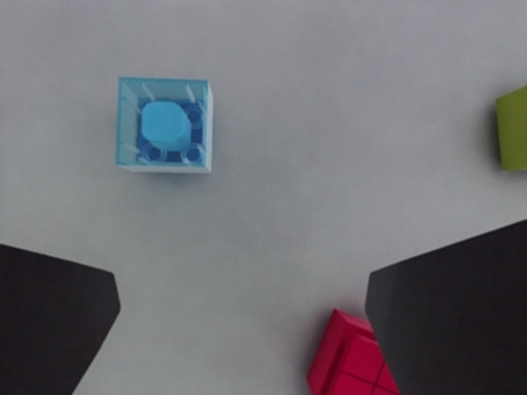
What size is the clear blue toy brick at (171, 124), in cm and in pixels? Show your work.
Actual span ~ 3.4 cm
Edge pixels: (117, 123), (212, 126)
Span in the image = sqrt((212 - 117)**2 + (126 - 123)**2) = 95 px
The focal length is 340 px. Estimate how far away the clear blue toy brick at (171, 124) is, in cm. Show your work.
Depth = focal length * actual span / span in the image = 340 * 3.4 / 95 = 12.2 cm
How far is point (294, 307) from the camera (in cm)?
14.6
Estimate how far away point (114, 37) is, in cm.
14.7
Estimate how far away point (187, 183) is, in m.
0.146
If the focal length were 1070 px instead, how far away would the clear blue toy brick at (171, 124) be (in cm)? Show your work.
Depth = focal length * actual span / span in the image = 1070 * 3.4 / 95 = 38.3 cm
